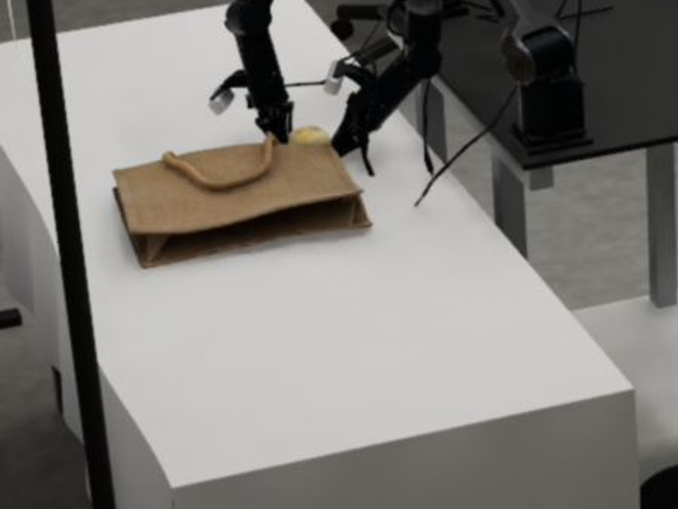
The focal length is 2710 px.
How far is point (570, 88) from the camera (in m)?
4.094
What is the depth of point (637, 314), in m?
4.897
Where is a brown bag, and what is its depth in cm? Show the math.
Position in the image: (301, 177)
Endpoints: (120, 216), (348, 174)
Apparent span = √((348 - 120)² + (216 - 174)²) = 232 px
Physical span ≈ 36.5 cm
Distance from the camera = focal length × physical span / apparent span = 2710 × 36.5 / 232 = 426.4 cm
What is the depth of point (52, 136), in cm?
299.7
